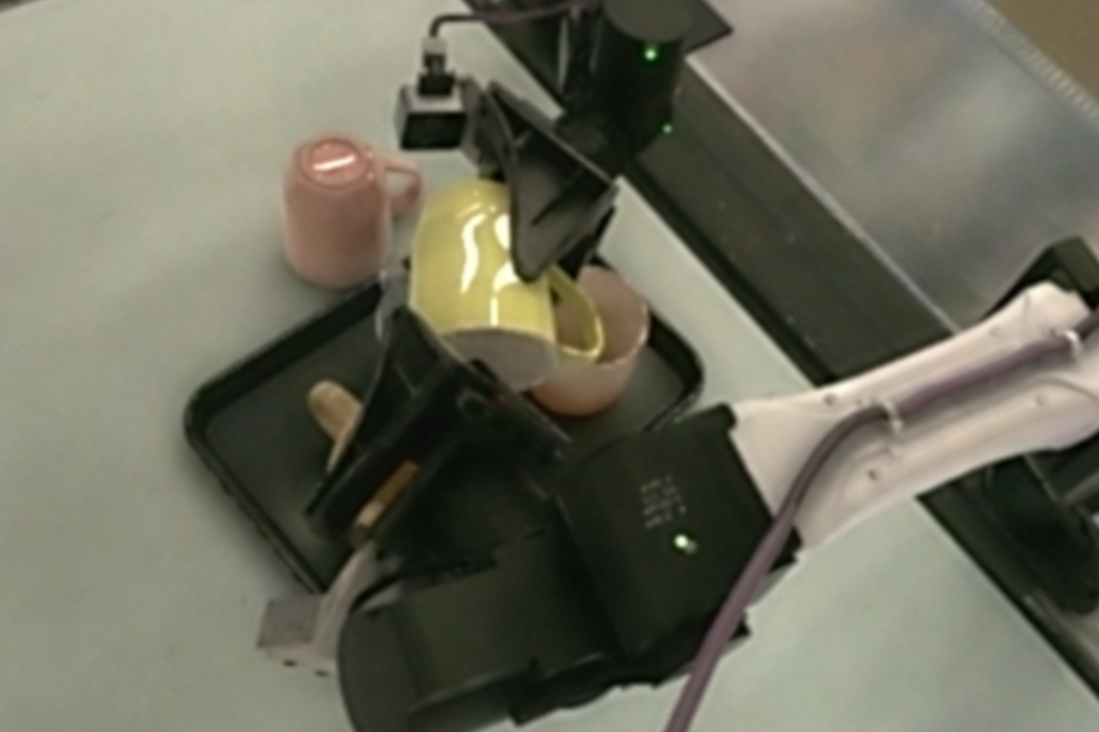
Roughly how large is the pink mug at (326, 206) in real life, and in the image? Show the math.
Actual span ~ 9.2 cm
Opposite edges: (283, 187), (391, 235)
Apparent span = sqrt((391 - 283)**2 + (235 - 187)**2) = 118 px
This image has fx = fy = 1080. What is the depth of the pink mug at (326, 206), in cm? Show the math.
Distance = focal length * actual span / apparent span = 1080 * 9.2 / 118 = 84.2 cm
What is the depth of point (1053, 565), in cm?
85.3
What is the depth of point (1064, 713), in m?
0.81
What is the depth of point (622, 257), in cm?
94.7
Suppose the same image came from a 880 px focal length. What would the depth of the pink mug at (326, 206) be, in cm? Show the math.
Distance = focal length * actual span / apparent span = 880 * 9.2 / 118 = 68.6 cm
